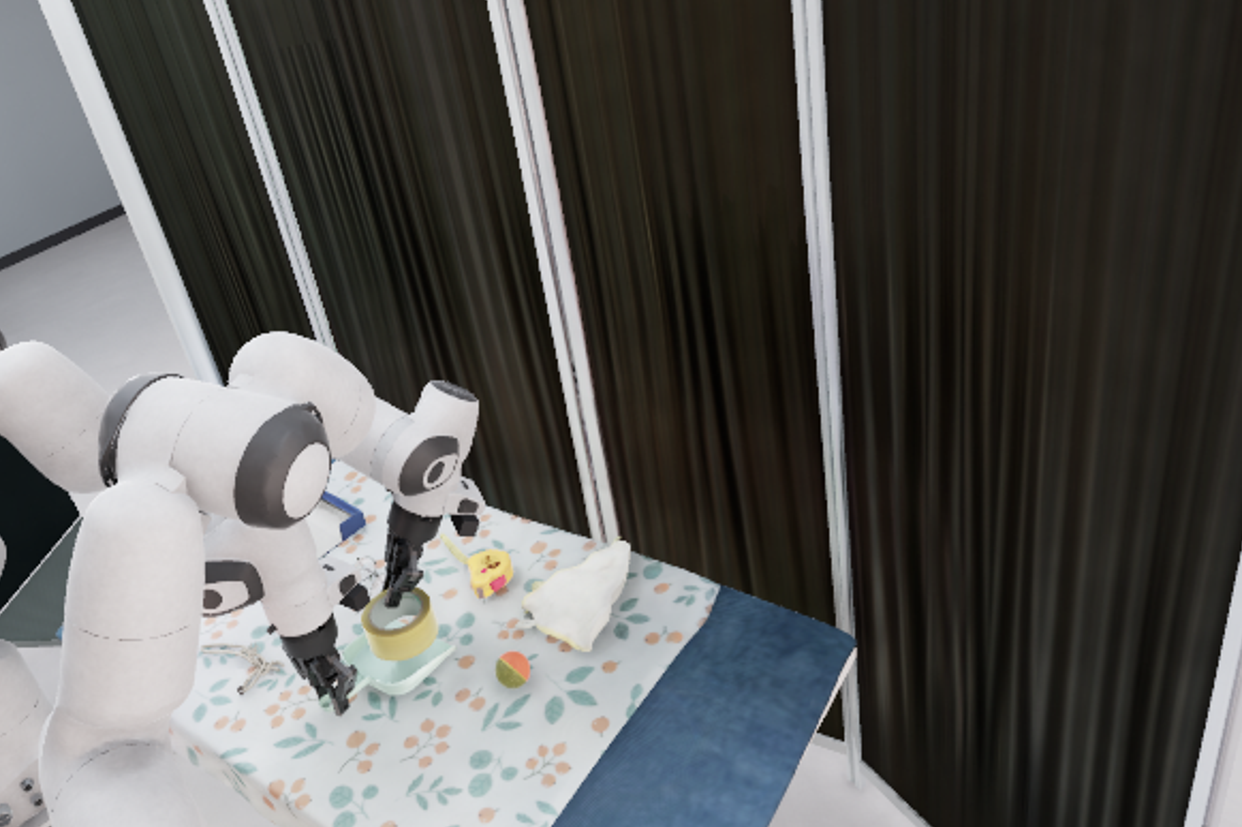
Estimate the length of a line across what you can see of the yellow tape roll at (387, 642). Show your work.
Actual span ≈ 9.9 cm
Edge pixels: (365, 636), (433, 611)
Span in the image = √((433 - 365)² + (636 - 611)²) = 72 px
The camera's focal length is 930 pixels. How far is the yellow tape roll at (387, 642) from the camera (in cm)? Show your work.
Distance = focal length × actual span / span in the image = 930 × 9.9 / 72 = 127.9 cm
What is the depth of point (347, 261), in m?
1.775
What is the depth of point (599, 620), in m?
1.328
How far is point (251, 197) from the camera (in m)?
1.809
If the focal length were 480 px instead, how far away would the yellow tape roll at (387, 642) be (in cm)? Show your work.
Distance = focal length × actual span / span in the image = 480 × 9.9 / 72 = 66.0 cm
